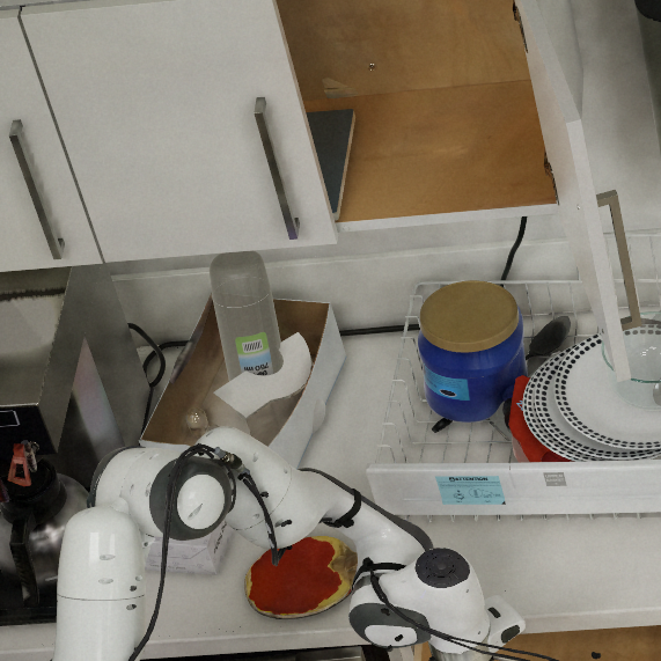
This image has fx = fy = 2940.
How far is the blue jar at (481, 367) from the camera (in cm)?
450.8
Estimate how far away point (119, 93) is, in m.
3.976
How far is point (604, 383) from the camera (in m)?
4.397
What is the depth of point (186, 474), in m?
3.612
